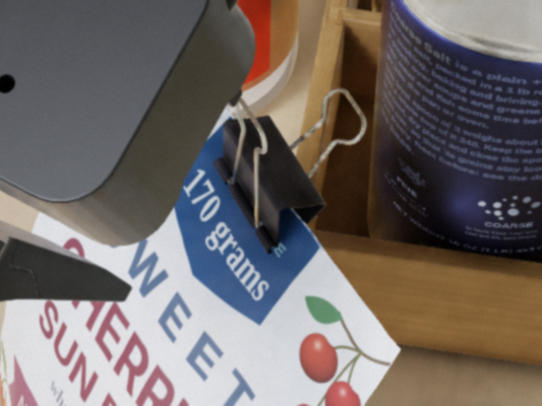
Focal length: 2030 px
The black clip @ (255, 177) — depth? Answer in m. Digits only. 0.513
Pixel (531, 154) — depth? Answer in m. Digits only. 0.609
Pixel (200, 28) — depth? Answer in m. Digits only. 0.324
